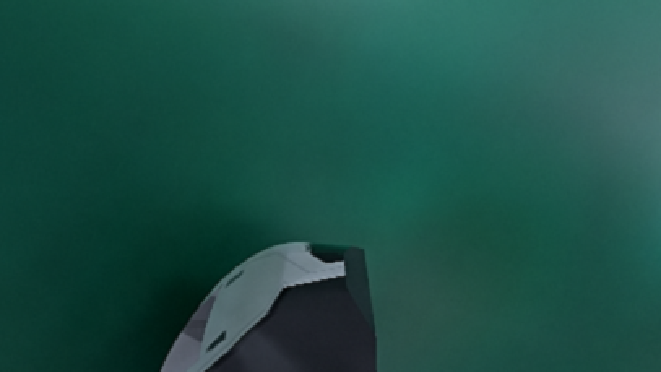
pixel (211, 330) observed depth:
144 mm
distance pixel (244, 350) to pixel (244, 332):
3 mm
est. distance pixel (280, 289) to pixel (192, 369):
20 mm
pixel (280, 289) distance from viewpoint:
139 mm
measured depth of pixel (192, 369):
139 mm
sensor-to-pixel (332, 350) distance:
135 mm
